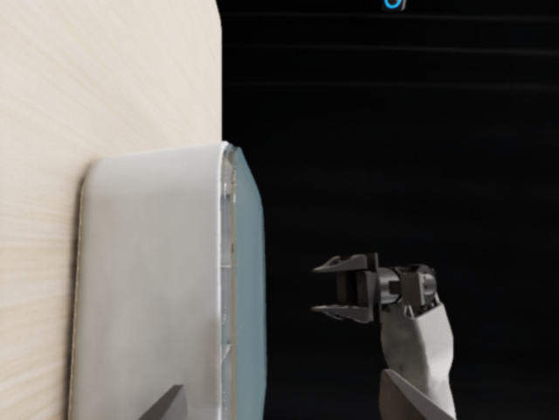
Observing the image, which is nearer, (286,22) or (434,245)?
(434,245)

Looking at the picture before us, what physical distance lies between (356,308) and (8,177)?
0.432 metres

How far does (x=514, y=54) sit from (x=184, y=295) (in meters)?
1.687

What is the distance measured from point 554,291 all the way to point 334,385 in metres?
0.925

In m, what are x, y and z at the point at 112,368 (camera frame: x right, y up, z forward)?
(-0.082, -0.078, 0.164)

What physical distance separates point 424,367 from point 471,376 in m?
0.984

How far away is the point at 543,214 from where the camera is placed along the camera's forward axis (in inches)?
51.49

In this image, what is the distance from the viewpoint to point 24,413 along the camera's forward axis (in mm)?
142

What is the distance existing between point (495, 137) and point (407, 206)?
1.434 ft

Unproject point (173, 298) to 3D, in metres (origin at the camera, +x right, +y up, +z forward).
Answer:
(-0.053, -0.044, 0.166)

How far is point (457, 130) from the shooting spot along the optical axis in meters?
1.337

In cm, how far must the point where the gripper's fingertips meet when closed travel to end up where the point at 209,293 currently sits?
7.4

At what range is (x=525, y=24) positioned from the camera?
4.472 ft

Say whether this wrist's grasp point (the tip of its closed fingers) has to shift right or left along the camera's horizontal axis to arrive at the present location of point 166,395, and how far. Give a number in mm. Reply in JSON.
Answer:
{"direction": "left", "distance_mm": 32}

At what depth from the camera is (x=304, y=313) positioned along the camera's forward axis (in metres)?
1.357

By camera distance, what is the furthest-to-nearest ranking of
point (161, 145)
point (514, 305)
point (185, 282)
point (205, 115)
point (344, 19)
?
point (344, 19)
point (514, 305)
point (205, 115)
point (161, 145)
point (185, 282)

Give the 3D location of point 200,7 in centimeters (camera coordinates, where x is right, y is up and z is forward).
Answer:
(-11.8, 30.1, 49.7)

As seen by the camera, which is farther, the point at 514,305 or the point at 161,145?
the point at 514,305

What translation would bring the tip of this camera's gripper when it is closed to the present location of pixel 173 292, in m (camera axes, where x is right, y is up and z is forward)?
(-0.054, 0.015, 0.064)

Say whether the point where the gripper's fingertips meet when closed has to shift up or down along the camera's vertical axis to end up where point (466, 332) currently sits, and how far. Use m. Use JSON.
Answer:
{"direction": "down", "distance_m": 0.420}

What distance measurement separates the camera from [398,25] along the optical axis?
1.387 meters

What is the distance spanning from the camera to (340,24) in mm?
1399

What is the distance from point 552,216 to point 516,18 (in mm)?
824

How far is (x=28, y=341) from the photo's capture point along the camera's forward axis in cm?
14.5

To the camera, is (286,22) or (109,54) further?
(286,22)

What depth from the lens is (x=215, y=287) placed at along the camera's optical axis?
0.164m

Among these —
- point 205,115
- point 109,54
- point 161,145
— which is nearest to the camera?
point 109,54
